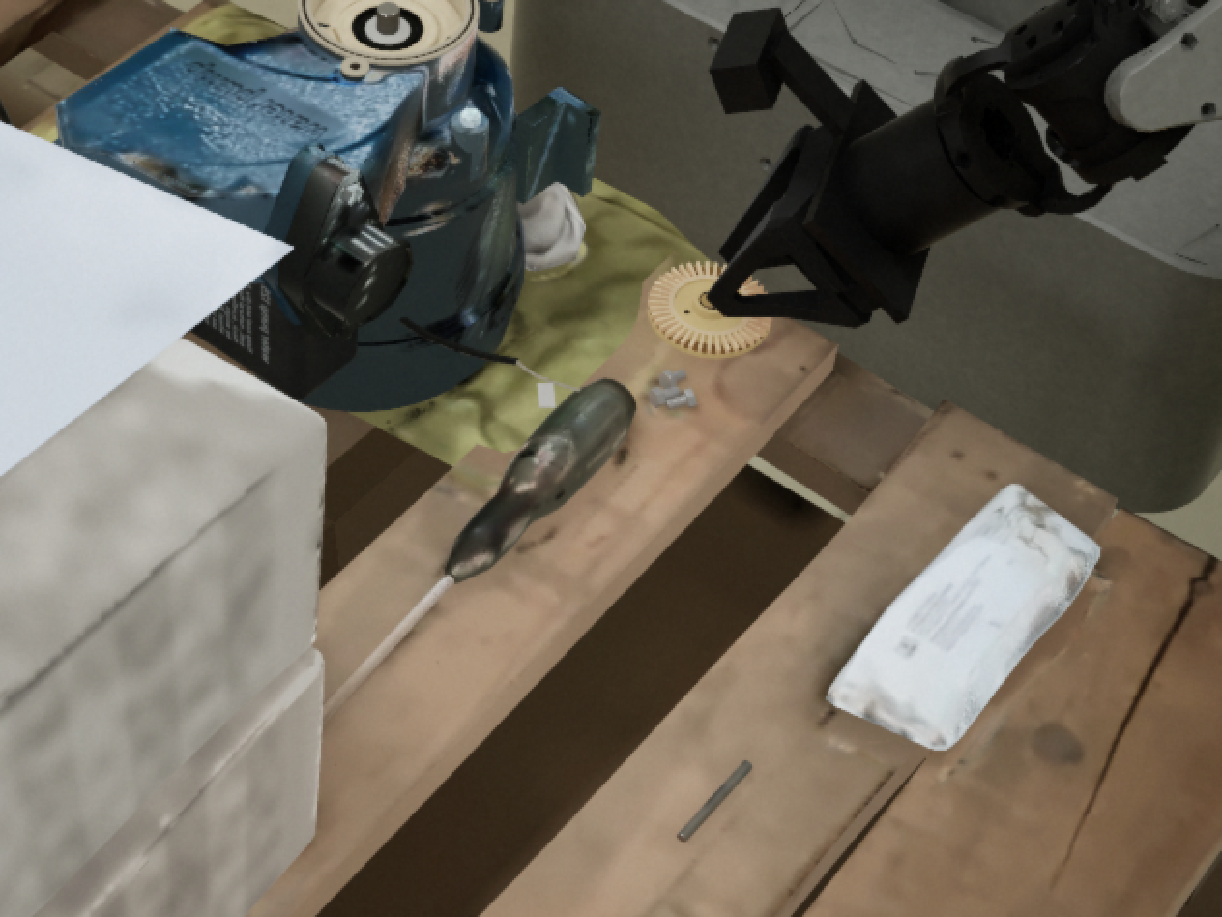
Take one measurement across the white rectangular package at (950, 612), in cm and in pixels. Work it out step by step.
Real span ≈ 5.8 cm
Endpoints: (912, 581), (1015, 665)
Apparent span = √((1015 - 912)² + (665 - 581)²) = 133 px
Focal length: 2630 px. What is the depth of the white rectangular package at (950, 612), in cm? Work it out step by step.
Distance = focal length · real span / apparent span = 2630 · 5.8 / 133 = 114.7 cm
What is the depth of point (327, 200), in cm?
101.1
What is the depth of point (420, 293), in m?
1.167
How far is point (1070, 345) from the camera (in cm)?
144.5
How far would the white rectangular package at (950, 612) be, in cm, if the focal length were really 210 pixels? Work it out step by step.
Distance = focal length · real span / apparent span = 210 · 5.8 / 133 = 9.2 cm
